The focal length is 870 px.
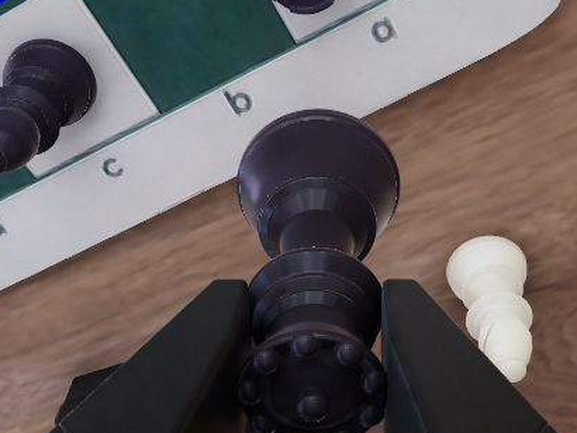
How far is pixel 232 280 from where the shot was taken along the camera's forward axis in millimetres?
106

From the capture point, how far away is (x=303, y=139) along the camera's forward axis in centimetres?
12.9

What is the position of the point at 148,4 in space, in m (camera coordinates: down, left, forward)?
(-0.049, 0.032, 0.206)

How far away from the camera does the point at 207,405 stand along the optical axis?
0.085m

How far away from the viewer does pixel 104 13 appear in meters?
0.208

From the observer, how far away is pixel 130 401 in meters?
0.080

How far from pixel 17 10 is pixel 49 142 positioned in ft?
0.114

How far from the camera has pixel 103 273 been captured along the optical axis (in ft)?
0.815

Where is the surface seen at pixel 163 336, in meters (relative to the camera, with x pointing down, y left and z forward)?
(0.013, 0.013, 0.092)

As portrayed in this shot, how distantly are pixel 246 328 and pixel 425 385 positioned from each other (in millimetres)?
31

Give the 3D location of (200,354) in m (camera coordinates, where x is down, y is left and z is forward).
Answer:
(0.014, 0.009, 0.088)

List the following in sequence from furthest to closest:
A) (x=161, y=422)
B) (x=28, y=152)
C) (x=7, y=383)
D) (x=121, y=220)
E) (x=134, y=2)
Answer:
(x=7, y=383), (x=121, y=220), (x=134, y=2), (x=28, y=152), (x=161, y=422)

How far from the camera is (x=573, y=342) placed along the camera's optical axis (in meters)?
0.252

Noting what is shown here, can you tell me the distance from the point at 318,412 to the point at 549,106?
14.5 centimetres

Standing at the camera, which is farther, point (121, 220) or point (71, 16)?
point (121, 220)

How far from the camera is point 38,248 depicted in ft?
0.793

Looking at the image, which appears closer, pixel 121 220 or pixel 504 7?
pixel 504 7

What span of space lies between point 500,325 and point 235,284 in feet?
0.394

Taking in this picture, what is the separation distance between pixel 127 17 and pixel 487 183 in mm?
100

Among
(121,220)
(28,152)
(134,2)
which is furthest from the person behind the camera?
(121,220)

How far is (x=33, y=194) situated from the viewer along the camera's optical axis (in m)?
0.233

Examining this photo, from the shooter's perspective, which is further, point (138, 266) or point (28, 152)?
point (138, 266)

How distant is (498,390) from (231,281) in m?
0.038
